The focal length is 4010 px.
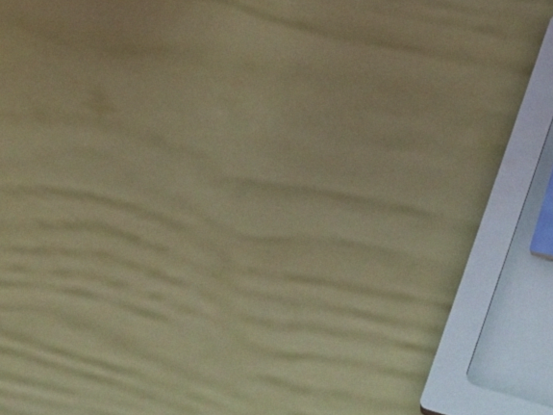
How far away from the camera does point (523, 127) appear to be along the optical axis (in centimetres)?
96.7

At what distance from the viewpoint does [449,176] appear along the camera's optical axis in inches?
38.09

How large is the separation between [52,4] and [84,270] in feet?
0.24

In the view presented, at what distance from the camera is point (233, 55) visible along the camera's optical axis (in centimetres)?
98.3

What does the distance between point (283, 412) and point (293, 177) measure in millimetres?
61

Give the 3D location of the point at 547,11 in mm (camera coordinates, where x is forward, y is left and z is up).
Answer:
(987, -67, 48)

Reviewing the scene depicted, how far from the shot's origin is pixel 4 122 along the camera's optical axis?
3.204 ft

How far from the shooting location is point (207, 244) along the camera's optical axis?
96.1 centimetres

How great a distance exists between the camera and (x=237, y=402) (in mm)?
943

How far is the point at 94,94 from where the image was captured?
3.213 ft

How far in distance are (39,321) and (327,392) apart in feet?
0.23

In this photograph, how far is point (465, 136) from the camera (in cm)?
97.2

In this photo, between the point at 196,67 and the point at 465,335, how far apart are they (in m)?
0.10

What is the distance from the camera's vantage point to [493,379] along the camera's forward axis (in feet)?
3.09

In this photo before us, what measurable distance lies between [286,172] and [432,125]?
38mm

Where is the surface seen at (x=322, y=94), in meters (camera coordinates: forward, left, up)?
(0.978, -0.011, 0.027)

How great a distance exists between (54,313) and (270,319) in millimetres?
51

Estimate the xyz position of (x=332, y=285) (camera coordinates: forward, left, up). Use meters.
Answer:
(0.956, -0.013, -0.019)
